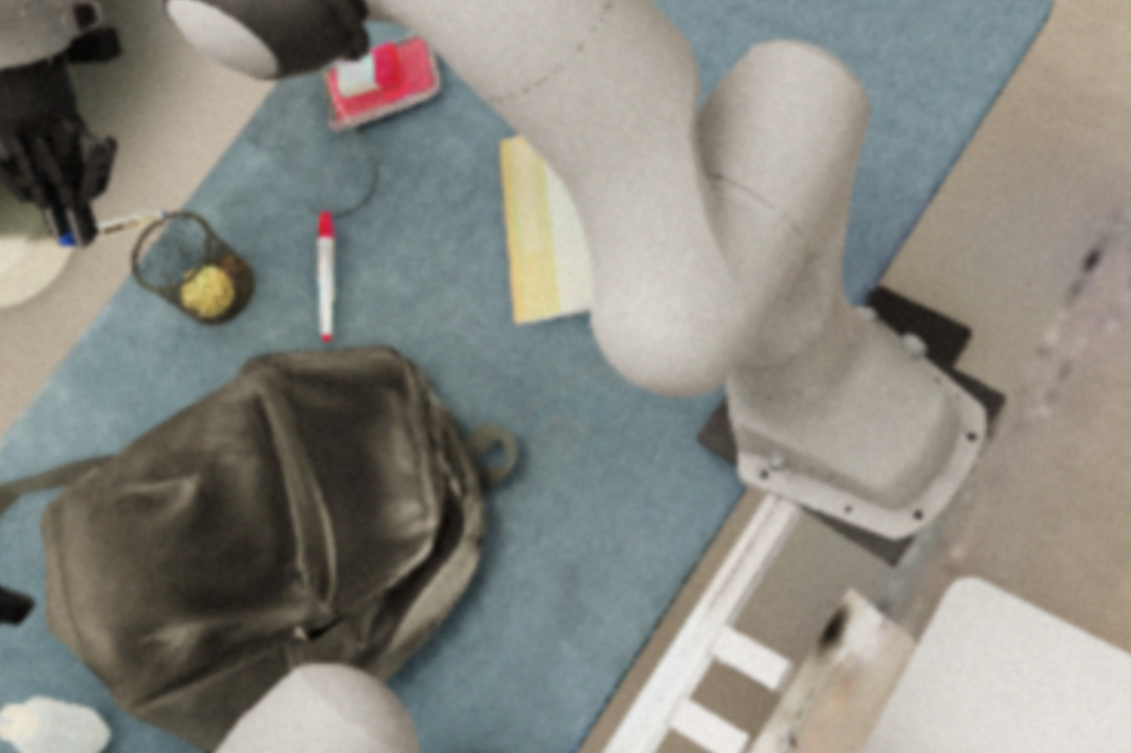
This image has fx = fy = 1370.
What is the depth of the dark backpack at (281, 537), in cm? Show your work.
Actual span ≈ 44.3 cm
Endpoints: (64, 645), (503, 428)
Span in the image = √((503 - 64)² + (645 - 428)²) = 490 px
Distance = focal length × actual span / span in the image = 1370 × 44.3 / 490 = 123.9 cm
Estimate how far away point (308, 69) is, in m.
0.758
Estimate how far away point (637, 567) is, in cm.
118.7
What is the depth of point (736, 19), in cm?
139.0
